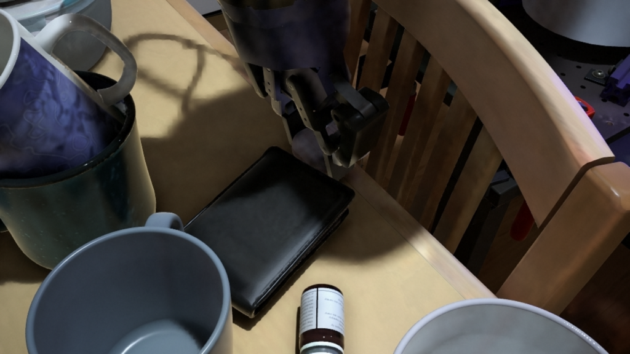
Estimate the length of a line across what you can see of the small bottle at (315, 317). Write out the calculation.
Real span ≈ 2.6 cm
Edges: (300, 317), (344, 317)
Span in pixels = 344 - 300 = 44 px
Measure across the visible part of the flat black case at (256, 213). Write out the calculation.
Real span ≈ 7.6 cm
Edges: (227, 186), (306, 261)
Span in pixels = √((306 - 227)² + (261 - 186)²) = 109 px
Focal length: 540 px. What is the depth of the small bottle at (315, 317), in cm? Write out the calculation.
Depth = focal length × real span / span in pixels = 540 × 2.6 / 44 = 31.9 cm
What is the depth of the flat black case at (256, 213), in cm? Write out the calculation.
Depth = focal length × real span / span in pixels = 540 × 7.6 / 109 = 37.7 cm
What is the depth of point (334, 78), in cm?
32.3
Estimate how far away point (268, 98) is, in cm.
48.5
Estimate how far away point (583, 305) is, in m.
1.229
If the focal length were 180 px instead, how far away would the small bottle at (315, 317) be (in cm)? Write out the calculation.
Depth = focal length × real span / span in pixels = 180 × 2.6 / 44 = 10.6 cm
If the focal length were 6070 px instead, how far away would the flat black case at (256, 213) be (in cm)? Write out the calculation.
Depth = focal length × real span / span in pixels = 6070 × 7.6 / 109 = 423.2 cm
